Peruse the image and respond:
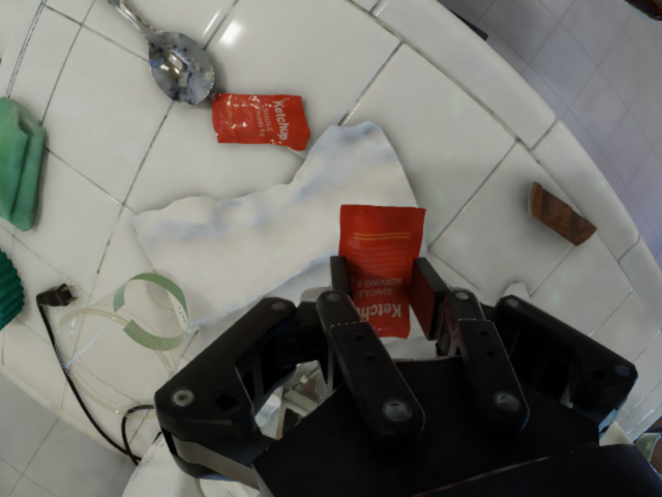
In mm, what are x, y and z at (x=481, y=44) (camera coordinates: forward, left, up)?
(219, -107, 143)

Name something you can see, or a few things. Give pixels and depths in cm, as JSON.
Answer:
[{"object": "clear cup", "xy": [119, 333], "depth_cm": 26.0}, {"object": "black power plug", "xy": [49, 297], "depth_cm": 29.1}, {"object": "metal utensil", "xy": [183, 67], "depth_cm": 22.7}, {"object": "green cloth", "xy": [9, 149], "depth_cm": 21.9}]

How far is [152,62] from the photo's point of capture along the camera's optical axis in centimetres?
22.0

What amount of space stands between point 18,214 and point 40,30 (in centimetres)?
16.5

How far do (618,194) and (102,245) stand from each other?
1.63 m

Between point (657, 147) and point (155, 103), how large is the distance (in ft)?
5.70

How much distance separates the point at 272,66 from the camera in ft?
0.76

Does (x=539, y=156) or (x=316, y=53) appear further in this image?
(x=539, y=156)

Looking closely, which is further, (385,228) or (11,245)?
(11,245)

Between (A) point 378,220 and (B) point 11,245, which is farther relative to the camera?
(B) point 11,245

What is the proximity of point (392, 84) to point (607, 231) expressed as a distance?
9.23 inches

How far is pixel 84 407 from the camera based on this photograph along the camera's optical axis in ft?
1.22

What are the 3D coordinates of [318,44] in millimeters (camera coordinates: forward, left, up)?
(225, 8, 138)

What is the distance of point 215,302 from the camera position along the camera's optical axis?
0.26 meters

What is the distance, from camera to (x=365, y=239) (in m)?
0.16

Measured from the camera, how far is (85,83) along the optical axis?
22.9 centimetres

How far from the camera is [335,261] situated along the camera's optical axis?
0.16 meters

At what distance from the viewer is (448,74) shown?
0.23m
